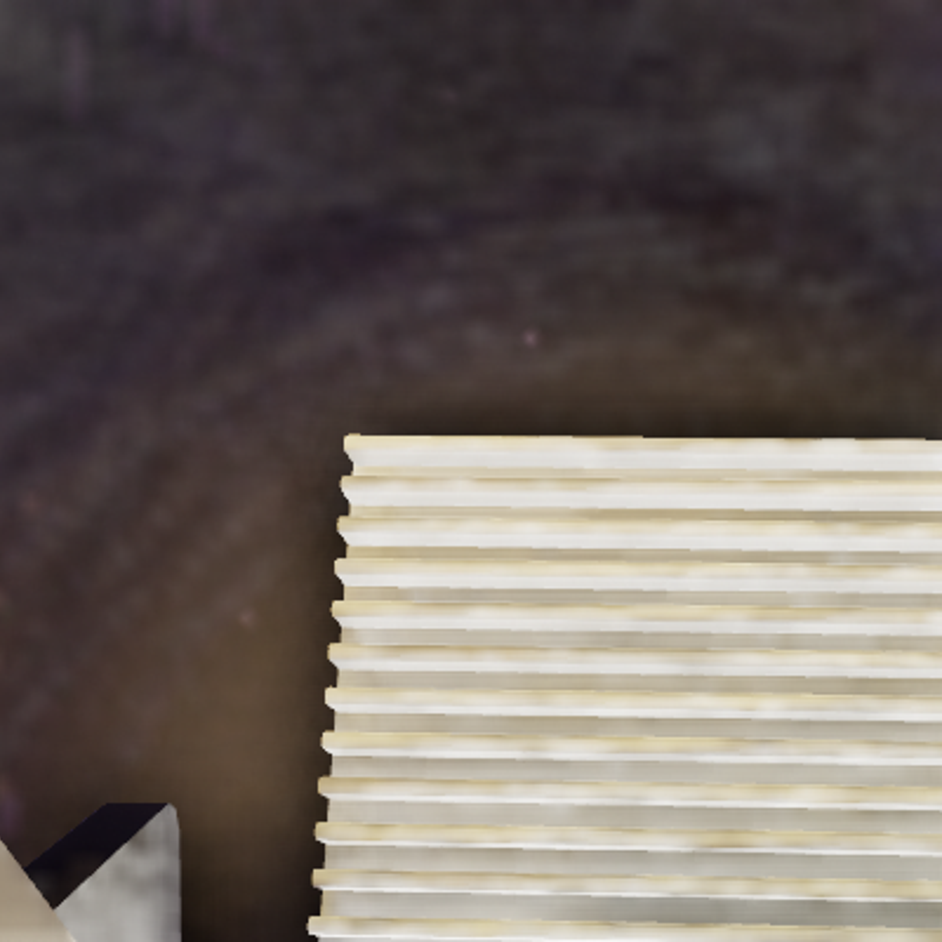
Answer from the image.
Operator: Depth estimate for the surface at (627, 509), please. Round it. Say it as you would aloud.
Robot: fifteen centimetres
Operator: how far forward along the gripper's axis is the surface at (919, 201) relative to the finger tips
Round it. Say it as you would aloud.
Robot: one centimetre
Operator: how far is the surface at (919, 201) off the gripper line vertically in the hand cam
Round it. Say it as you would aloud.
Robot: six centimetres up
